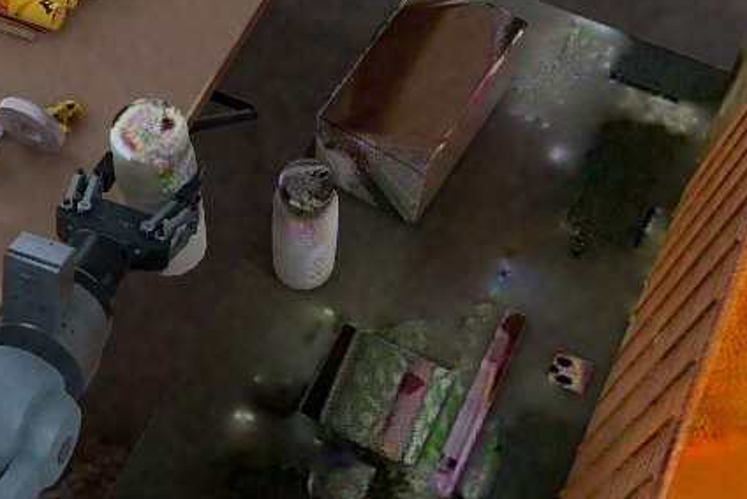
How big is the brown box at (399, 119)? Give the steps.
True size ≈ 27.1 cm
Opposite edges: (350, 192), (481, 0)
Size in the image = √((481 − 350)² + (192 − 0)²) = 232 px
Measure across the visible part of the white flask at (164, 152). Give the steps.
True size ≈ 6.3 cm
Opposite edges: (114, 164), (193, 146)
Size in the image = √((193 − 114)² + (164 − 146)²) = 81 px
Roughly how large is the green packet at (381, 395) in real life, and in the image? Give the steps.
True size ≈ 13.3 cm
Opposite edges: (320, 365), (433, 421)
Size in the image = √((433 − 320)² + (421 − 365)²) = 126 px
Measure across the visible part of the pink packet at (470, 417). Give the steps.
True size ≈ 22.3 cm
Opposite edges: (437, 493), (518, 312)
Size in the image = √((518 − 437)² + (493 − 312)²) = 198 px
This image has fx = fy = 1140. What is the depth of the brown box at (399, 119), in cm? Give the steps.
Depth = focal length × true size / size in the image = 1140 × 27.1 / 232 = 133.2 cm
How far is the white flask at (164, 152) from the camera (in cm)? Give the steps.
Depth = focal length × true size / size in the image = 1140 × 6.3 / 81 = 88.7 cm
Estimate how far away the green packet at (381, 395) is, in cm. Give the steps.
Depth = focal length × true size / size in the image = 1140 × 13.3 / 126 = 120.3 cm
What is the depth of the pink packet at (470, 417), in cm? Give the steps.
Depth = focal length × true size / size in the image = 1140 × 22.3 / 198 = 128.4 cm
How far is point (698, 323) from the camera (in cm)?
88.7
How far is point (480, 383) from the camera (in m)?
1.228
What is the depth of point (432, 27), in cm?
132.1
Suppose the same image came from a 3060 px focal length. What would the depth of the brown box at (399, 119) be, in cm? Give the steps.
Depth = focal length × true size / size in the image = 3060 × 27.1 / 232 = 357.4 cm
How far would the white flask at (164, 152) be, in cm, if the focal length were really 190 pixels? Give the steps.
Depth = focal length × true size / size in the image = 190 × 6.3 / 81 = 14.8 cm
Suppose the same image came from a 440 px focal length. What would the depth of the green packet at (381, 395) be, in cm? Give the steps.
Depth = focal length × true size / size in the image = 440 × 13.3 / 126 = 46.4 cm
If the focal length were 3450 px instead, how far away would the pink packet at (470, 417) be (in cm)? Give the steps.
Depth = focal length × true size / size in the image = 3450 × 22.3 / 198 = 388.6 cm
